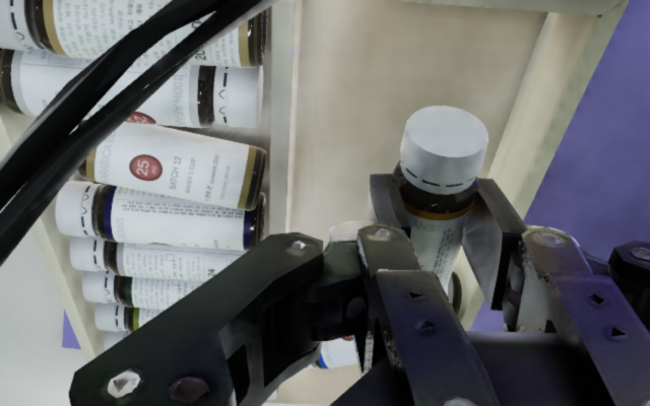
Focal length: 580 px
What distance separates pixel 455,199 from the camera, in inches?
6.1
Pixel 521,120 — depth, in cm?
19.9
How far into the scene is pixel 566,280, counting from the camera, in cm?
10.4
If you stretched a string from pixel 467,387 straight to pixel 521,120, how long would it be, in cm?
14.0
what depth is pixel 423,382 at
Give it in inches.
3.1
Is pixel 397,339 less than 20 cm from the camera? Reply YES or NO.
YES
